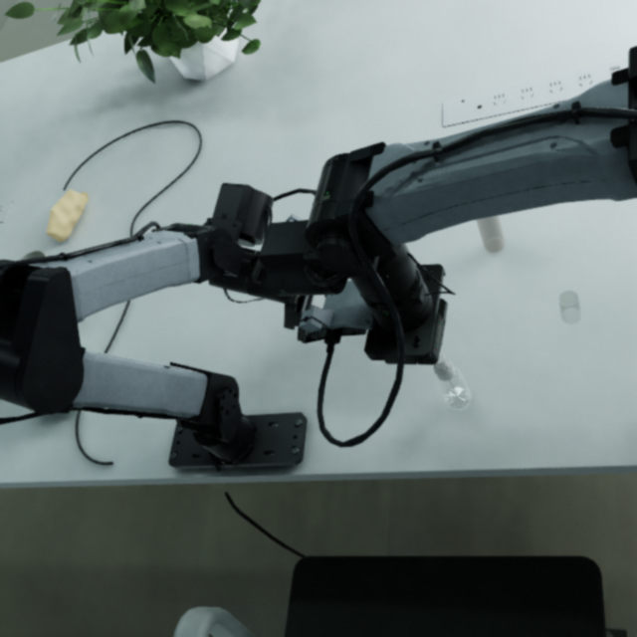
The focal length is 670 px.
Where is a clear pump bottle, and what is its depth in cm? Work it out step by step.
Pixel: (449, 381)
Opposite edges: (438, 388), (462, 375)
Size in pixels = √((462 − 438)² + (388 − 375)²) = 27 px
Physical size ≈ 3.2 cm
Depth = focal length × physical size ÷ size in pixels = 670 × 3.2 ÷ 27 = 79.4 cm
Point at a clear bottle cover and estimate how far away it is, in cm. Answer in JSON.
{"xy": [571, 304], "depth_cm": 79.5}
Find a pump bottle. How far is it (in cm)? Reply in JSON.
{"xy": [490, 230], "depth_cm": 88.0}
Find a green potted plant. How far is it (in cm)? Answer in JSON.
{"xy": [184, 24], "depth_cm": 118.9}
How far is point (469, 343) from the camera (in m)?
0.865
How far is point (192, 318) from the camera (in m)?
1.074
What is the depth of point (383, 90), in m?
1.184
